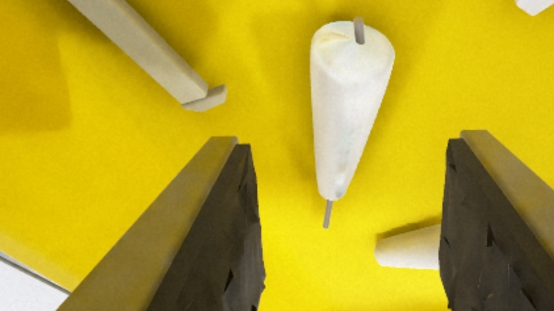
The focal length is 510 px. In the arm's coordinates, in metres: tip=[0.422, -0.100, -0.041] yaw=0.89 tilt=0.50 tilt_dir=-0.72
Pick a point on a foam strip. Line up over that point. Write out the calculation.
Foam strip: pixel (141, 37)
Spot straight below the gripper: (348, 92)
Gap right in the picture ≈ -0.040 m
Gap up in the picture ≈ 0.004 m
Picture right, in the arm's axes = (cos(yaw), sin(yaw)) = (cos(0.89), sin(0.89)) = (0.629, 0.777)
Picture up, in the arm's axes = (-sin(yaw), cos(yaw)) = (-0.777, 0.629)
Move = gap right × picture right + gap up × picture up = -0.040 × (0.629, 0.777) + 0.004 × (-0.777, 0.629) = (-0.028, -0.029) m
New position = tip + move = (0.422, -0.100) + (-0.028, -0.029) = (0.394, -0.129) m
Distance to move = √((-0.028)² + (-0.029)²) = 0.040 m
Lined up to begin with (within 0.02 m)? 0.040 ≥ 0.02, so no
